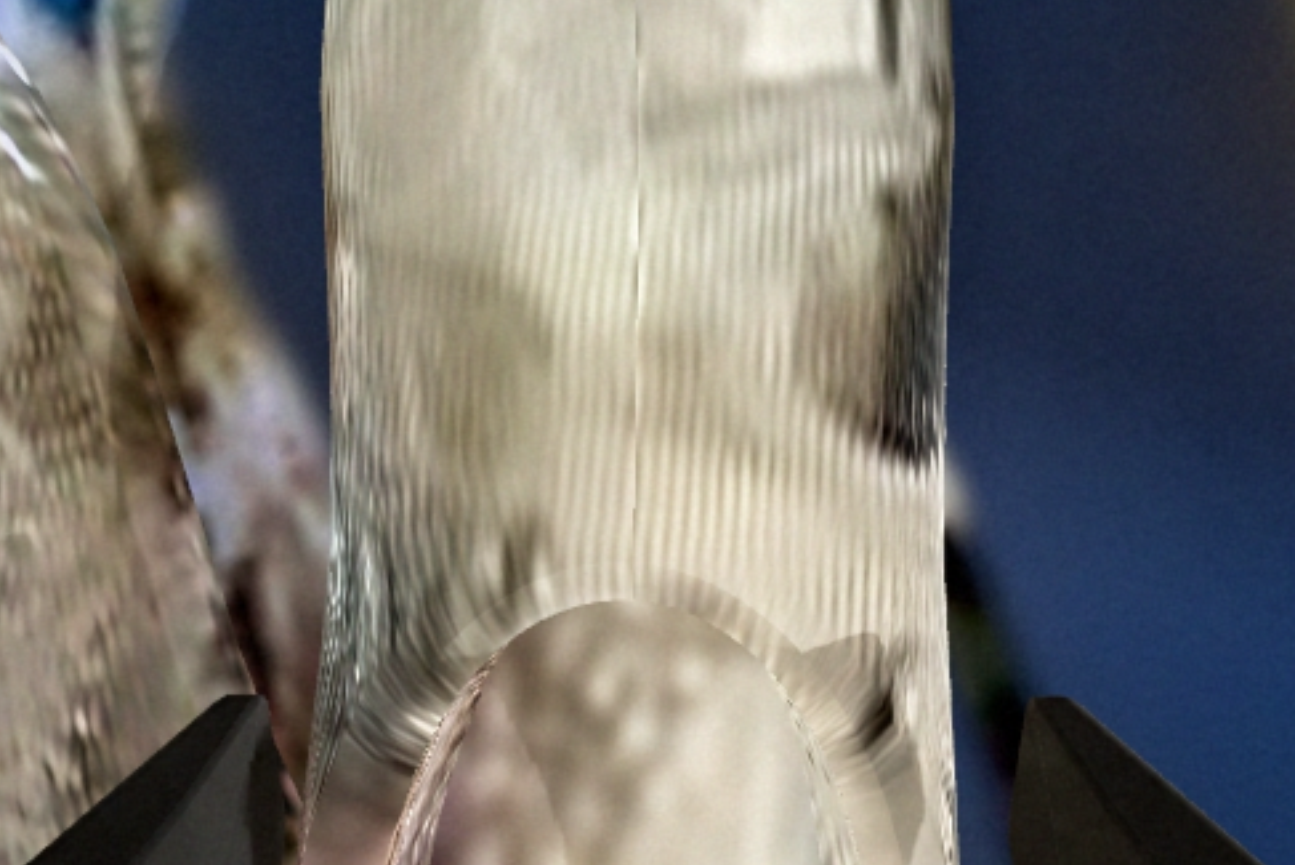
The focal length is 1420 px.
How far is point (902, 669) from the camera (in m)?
0.116
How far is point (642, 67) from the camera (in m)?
0.137
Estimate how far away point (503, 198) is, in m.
0.128
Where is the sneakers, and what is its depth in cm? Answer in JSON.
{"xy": [535, 501], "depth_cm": 11.2}
